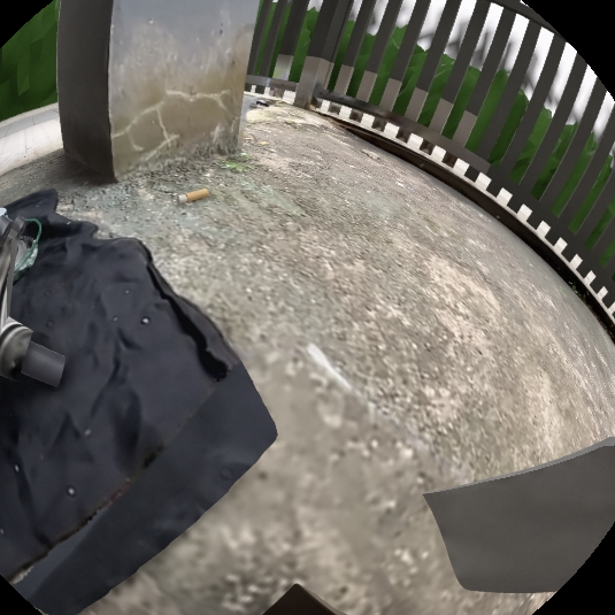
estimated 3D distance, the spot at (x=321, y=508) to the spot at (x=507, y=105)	1.42 meters
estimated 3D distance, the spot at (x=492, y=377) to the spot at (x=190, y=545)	0.33 meters
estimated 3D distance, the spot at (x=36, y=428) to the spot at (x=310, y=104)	1.58 meters
